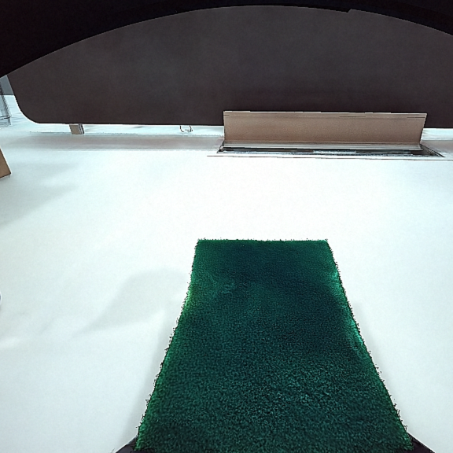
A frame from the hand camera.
What is the real-world size of the hatch cover at its longest?
A) 194 millimetres
B) 701 millimetres
C) 369 millimetres
D) 102 millimetres
C)
The hatch cover width?
A) 213 millimetres
B) 65 millimetres
C) 143 millimetres
D) 97 millimetres
B)
In this picture, how far from the camera is the hatch cover?
A) 162 millimetres
B) 552 millimetres
C) 1017 millimetres
D) 299 millimetres
B)
